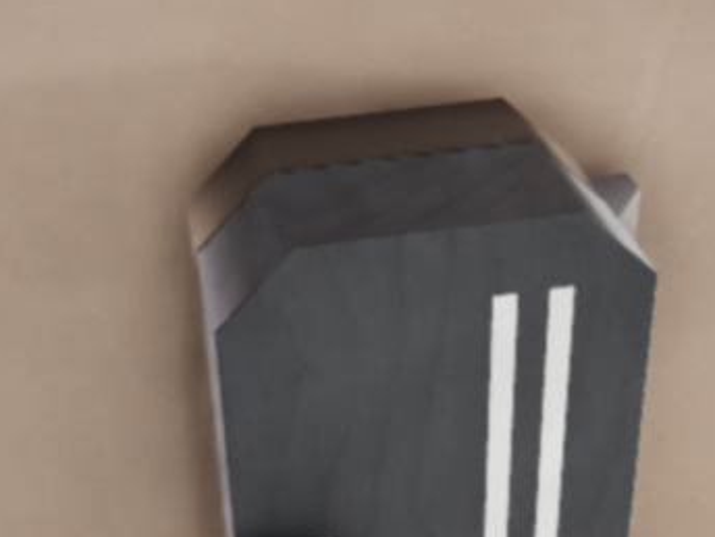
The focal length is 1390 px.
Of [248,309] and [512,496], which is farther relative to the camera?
[512,496]

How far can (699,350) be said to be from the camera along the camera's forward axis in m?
0.222

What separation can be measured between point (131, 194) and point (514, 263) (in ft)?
0.181

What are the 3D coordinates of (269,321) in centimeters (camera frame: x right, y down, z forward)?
(-1.0, 0.6, 16.2)

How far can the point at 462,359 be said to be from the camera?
17.1cm

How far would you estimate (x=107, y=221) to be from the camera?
18.9 centimetres

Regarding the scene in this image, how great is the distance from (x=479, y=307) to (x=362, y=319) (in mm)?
14

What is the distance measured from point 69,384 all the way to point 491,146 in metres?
0.071

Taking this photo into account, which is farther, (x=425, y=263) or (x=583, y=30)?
(x=583, y=30)

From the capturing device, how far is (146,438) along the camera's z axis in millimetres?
210

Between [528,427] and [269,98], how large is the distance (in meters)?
0.055

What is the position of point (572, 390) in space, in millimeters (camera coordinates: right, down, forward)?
(27, 15, 177)

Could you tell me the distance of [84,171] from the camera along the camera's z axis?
18.5 centimetres

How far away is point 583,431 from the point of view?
181mm

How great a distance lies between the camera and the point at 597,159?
200 mm

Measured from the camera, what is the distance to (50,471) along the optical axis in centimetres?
20.9
